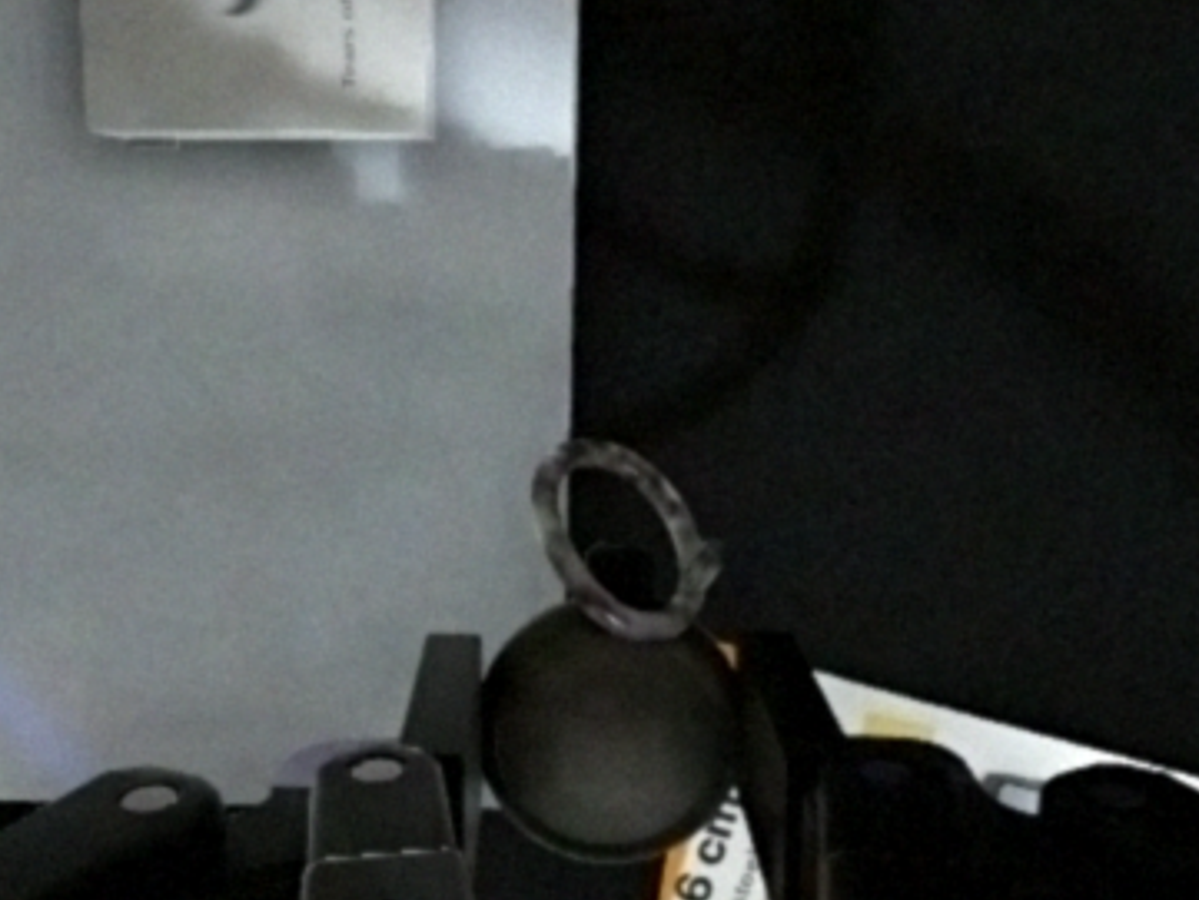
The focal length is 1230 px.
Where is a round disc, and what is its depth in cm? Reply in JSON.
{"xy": [576, 715], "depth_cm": 14.7}
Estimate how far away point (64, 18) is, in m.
0.188
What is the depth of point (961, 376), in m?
0.213
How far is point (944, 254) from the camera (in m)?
0.209
